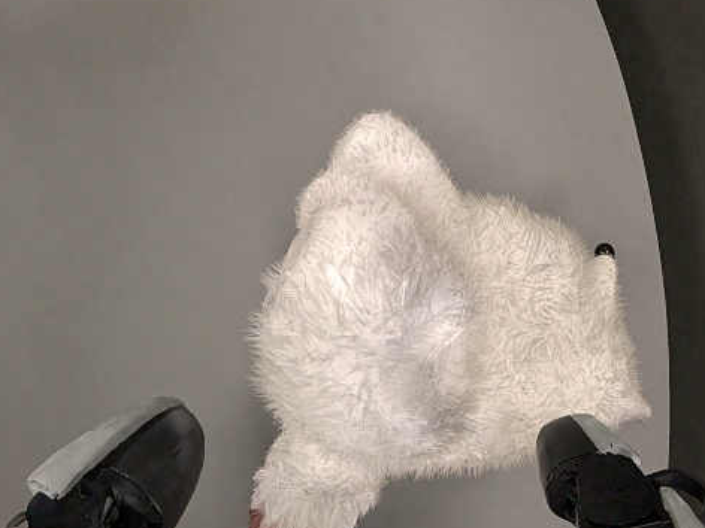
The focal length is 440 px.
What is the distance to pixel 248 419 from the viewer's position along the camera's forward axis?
0.853 ft

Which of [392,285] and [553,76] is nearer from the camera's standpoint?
[392,285]

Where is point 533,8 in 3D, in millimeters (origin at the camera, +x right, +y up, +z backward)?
(123, 178, -253)

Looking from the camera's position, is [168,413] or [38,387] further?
[38,387]

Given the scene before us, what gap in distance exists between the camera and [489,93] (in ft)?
0.83

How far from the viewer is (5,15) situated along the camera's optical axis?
278mm

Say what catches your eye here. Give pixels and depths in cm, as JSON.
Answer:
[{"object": "white plush toy", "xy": [389, 284], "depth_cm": 11.5}]

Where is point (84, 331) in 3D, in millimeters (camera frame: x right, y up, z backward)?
(-187, -47, -267)

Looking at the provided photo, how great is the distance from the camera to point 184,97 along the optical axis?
265 millimetres

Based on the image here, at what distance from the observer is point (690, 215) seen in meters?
0.39

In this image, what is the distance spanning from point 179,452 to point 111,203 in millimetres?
229

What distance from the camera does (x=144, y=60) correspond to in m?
0.27

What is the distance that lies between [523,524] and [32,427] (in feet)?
1.22

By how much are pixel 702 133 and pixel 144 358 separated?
0.54 m

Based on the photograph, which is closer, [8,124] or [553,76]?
[553,76]

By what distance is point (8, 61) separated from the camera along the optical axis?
0.907ft

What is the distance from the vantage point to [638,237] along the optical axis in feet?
0.81

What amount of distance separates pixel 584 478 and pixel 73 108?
359 mm
